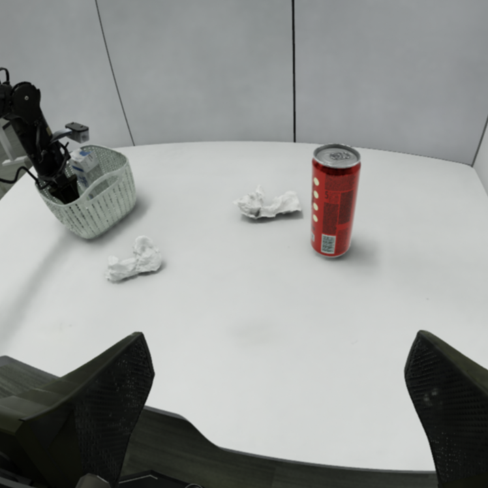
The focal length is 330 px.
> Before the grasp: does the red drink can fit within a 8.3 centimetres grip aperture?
yep
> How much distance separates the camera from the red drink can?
35.4 centimetres
